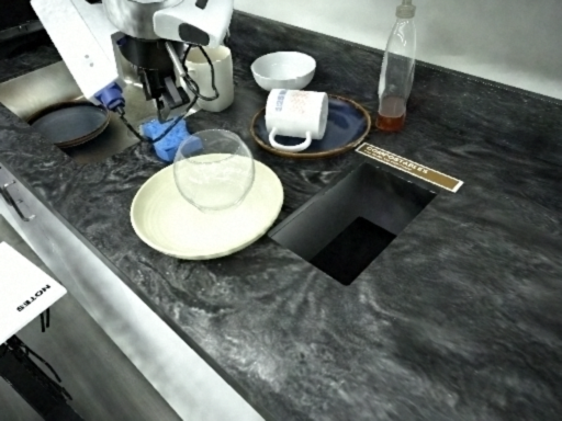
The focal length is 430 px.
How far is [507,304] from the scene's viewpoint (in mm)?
520

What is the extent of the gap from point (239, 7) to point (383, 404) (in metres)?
0.938

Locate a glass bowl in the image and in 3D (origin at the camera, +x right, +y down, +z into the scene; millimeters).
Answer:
[211,170], at (-95, -54, 583)

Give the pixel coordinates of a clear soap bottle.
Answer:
(401, 88)

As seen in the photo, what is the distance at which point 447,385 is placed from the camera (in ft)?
1.484

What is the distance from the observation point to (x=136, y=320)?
784 millimetres

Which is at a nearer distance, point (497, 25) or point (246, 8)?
point (497, 25)

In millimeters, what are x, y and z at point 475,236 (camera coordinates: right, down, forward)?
(274, 36, 603)

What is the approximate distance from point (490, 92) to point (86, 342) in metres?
1.446

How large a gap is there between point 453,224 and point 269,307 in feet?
0.974

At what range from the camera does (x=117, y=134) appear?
1131mm

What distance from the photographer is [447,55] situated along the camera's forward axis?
29.61 inches

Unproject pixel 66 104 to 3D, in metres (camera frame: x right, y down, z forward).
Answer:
(-0.604, -0.298, 1.207)

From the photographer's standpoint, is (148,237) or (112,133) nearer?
(148,237)

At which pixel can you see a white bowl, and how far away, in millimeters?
(294,70), 977 millimeters

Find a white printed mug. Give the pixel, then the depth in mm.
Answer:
(310, 111), 724 mm

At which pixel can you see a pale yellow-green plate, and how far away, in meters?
(167, 213), 0.663 meters

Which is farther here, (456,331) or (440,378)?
(456,331)

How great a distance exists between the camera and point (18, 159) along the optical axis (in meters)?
0.806

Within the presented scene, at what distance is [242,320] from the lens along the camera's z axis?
1.718ft

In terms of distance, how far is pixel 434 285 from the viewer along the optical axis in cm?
54.6

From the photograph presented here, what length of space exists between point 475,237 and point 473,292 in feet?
0.321
